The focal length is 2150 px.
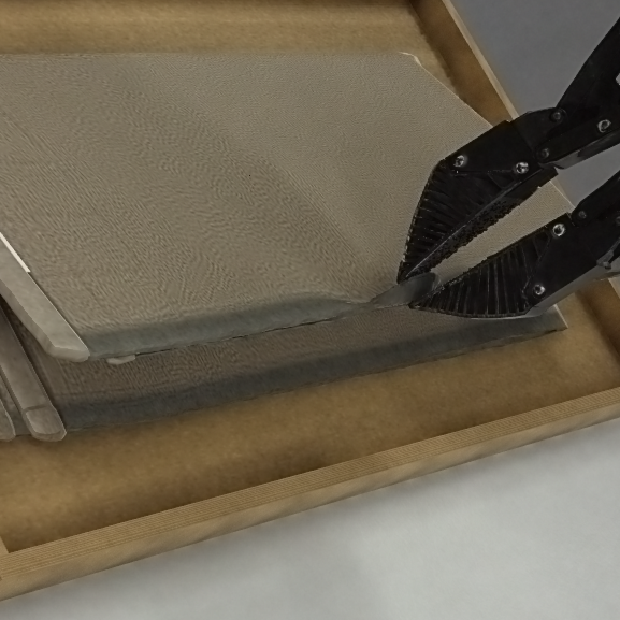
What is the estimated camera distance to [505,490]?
97.8cm

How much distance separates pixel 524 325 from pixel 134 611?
334 millimetres

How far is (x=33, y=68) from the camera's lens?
875 millimetres

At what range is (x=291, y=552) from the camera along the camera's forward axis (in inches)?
33.41

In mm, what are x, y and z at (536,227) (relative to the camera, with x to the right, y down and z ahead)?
(106, -39, 1013)

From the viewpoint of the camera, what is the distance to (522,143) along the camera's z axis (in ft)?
2.798

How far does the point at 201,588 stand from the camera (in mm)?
801

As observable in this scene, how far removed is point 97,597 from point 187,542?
5.3cm

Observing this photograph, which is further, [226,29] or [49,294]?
[226,29]

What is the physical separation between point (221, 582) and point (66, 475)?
3.14 inches

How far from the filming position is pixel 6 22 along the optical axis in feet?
2.937

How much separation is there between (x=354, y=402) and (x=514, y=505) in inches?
4.14

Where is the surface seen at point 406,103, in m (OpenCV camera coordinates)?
(0.047, -0.100, 1.044)

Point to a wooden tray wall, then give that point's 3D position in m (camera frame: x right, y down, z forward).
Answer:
(404, 467), at (0.039, 0.066, 0.896)

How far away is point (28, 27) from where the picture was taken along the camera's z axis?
0.904 meters

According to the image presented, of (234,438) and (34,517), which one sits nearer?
(34,517)

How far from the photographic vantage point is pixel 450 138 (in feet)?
3.396

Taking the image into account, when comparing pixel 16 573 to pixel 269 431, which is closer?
pixel 16 573
